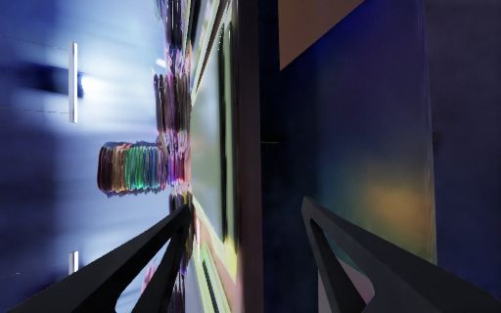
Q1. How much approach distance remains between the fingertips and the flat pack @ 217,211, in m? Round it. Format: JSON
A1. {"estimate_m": 0.05}

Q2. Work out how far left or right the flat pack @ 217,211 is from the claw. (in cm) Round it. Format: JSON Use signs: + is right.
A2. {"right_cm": -3}

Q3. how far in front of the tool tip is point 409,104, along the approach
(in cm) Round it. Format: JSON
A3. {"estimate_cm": 16}

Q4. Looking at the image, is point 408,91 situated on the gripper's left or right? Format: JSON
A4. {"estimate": "right"}

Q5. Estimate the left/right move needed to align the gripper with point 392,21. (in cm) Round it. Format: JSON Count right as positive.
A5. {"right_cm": 25}

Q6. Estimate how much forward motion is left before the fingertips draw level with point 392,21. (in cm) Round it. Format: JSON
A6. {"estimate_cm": 25}

